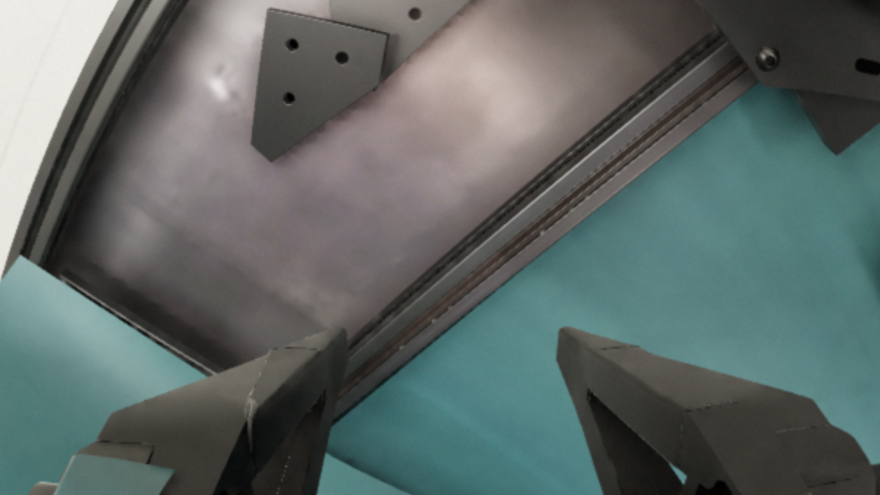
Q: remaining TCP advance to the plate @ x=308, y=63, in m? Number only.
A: 0.097
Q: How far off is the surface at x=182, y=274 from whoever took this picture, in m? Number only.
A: 0.284
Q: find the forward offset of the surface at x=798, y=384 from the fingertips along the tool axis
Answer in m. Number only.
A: 0.091
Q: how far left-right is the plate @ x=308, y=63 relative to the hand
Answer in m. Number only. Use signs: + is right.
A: -0.052
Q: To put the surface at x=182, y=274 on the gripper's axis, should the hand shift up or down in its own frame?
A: down
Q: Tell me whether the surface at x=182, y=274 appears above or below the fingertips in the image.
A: above
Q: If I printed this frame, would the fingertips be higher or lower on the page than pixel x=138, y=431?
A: higher
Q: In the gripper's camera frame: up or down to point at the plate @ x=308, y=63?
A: up
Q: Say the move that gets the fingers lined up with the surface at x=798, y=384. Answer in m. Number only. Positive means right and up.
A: +0.183, -0.090
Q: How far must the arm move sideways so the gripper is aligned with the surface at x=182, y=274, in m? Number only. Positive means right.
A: -0.131
